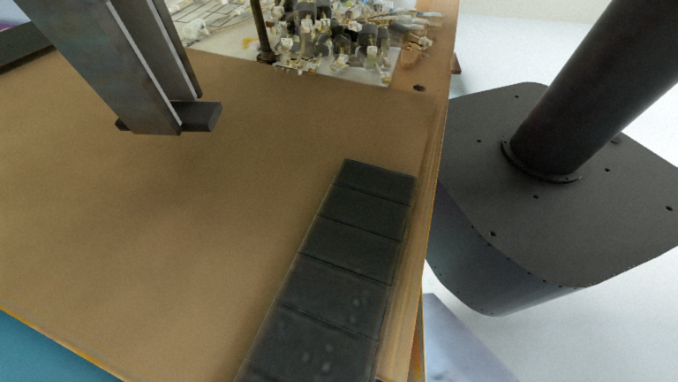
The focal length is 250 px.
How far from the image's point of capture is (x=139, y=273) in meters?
0.103

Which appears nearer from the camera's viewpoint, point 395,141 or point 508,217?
point 395,141

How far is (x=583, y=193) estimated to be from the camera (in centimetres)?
57.0

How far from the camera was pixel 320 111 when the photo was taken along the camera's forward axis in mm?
170

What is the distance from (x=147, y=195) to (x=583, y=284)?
64.9 centimetres

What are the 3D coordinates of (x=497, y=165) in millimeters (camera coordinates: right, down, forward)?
(394, -63, 619)

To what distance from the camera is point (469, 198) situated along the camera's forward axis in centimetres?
56.0

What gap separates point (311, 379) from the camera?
0.079 metres

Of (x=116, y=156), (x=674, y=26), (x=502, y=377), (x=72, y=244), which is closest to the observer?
(x=72, y=244)

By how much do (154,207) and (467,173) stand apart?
62.8cm

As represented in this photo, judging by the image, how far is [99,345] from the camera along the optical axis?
0.088 metres

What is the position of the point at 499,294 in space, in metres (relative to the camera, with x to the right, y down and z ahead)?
(0.364, 0.235, 0.564)

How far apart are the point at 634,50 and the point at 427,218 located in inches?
21.42

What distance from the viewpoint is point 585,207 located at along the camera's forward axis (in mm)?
547

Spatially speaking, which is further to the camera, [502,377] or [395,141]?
[502,377]

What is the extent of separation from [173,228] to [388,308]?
10.2 centimetres

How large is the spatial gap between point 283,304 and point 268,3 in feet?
1.123

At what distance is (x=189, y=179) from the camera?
0.133 metres

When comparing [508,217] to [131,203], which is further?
[508,217]

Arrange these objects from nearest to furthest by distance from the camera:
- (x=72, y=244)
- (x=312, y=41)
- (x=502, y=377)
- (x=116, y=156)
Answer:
(x=72, y=244)
(x=116, y=156)
(x=312, y=41)
(x=502, y=377)

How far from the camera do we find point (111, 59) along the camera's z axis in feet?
0.258

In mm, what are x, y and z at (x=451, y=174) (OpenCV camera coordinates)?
(272, -39, 601)

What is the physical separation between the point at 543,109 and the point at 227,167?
66.1cm
